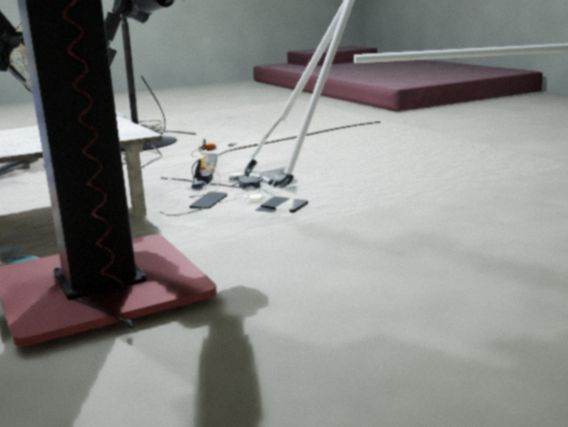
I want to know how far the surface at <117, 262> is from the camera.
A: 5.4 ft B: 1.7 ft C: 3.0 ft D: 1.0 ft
A: 5.4 ft
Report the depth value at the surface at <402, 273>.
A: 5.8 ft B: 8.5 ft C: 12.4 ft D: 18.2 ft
A: 5.8 ft
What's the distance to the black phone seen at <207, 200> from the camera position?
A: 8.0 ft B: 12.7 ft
A: 8.0 ft
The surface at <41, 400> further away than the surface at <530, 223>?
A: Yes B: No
B: No
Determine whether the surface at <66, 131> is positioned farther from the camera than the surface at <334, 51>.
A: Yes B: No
B: No
